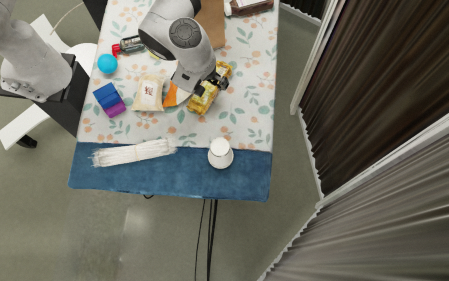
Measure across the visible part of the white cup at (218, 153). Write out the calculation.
Physical span ≈ 7.4 cm
Edge pixels: (207, 153), (233, 153)
Apparent span = 233 - 207 = 26 px
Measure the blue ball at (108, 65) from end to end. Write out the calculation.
Physical span ≈ 6.2 cm
Edge pixels: (100, 56), (114, 71)
Apparent span = √((114 - 100)² + (71 - 56)²) = 21 px
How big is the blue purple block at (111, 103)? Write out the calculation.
Physical span ≈ 9.5 cm
Edge pixels: (101, 86), (118, 114)
Apparent span = √((118 - 101)² + (114 - 86)²) = 33 px
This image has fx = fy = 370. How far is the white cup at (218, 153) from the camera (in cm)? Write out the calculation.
Distance = focal length × physical span / apparent span = 370 × 7.4 / 26 = 105.3 cm
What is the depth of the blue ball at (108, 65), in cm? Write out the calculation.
Distance = focal length × physical span / apparent span = 370 × 6.2 / 21 = 109.2 cm
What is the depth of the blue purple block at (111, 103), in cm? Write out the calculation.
Distance = focal length × physical span / apparent span = 370 × 9.5 / 33 = 106.5 cm
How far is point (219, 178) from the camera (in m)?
1.069
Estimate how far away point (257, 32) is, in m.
1.232
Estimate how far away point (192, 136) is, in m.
1.111
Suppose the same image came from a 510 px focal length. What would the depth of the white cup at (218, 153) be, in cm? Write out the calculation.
Distance = focal length × physical span / apparent span = 510 × 7.4 / 26 = 145.2 cm
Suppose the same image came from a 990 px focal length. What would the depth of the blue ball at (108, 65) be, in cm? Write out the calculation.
Distance = focal length × physical span / apparent span = 990 × 6.2 / 21 = 292.3 cm
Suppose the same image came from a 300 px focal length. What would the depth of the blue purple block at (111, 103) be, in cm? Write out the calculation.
Distance = focal length × physical span / apparent span = 300 × 9.5 / 33 = 86.4 cm
